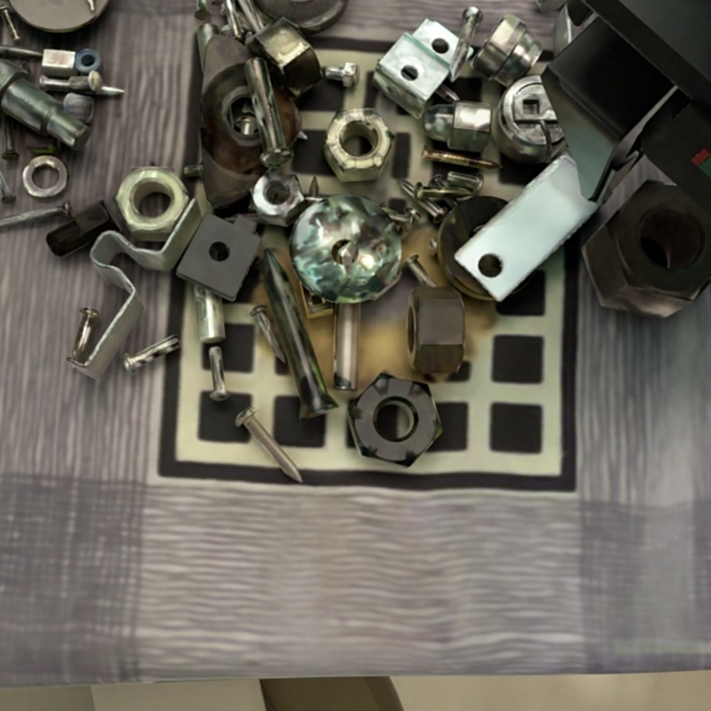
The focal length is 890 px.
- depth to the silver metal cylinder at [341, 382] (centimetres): 25
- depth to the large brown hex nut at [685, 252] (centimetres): 25
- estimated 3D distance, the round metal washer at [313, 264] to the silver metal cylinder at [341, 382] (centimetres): 3
